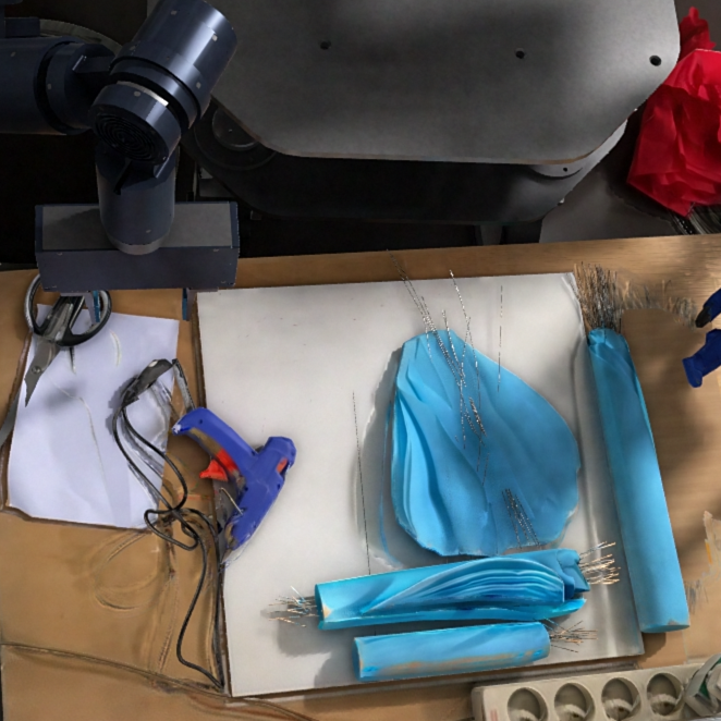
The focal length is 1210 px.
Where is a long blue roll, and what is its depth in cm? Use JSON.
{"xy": [658, 579], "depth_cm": 113.6}
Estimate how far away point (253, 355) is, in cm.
119.8
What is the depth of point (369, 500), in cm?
116.2
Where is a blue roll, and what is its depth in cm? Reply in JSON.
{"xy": [551, 582], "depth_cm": 110.6}
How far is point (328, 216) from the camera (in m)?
1.26
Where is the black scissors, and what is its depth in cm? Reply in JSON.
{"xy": [58, 329], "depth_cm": 117.3}
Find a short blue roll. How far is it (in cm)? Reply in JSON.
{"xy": [434, 660], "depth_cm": 108.2}
